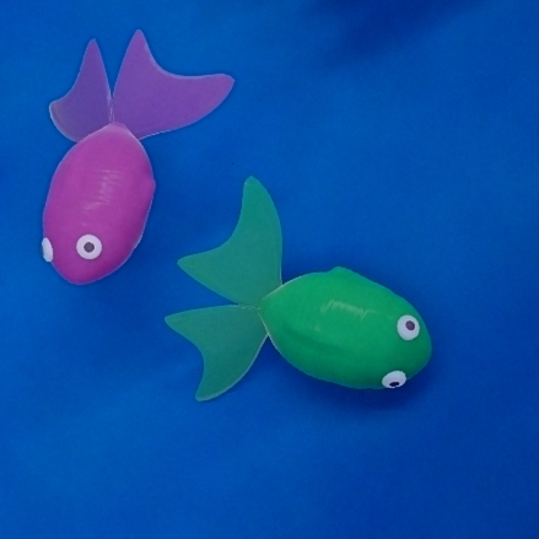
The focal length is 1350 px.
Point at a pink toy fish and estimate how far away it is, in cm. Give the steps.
Location: (84, 183)
Endpoints: (44, 256), (159, 66)
Apparent size = √((159 − 44)² + (256 − 66)²) = 222 px
True size ≈ 3.4 cm
Depth = focal length × true size / apparent size = 1350 × 3.4 / 222 = 20.7 cm
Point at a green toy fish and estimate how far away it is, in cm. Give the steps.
Location: (362, 345)
Endpoints: (186, 256), (346, 386)
Apparent size = √((346 − 186)² + (386 − 256)²) = 206 px
True size ≈ 3.1 cm
Depth = focal length × true size / apparent size = 1350 × 3.1 / 206 = 20.3 cm
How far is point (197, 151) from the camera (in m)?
0.234
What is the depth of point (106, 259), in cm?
19.9
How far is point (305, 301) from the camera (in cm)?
20.4
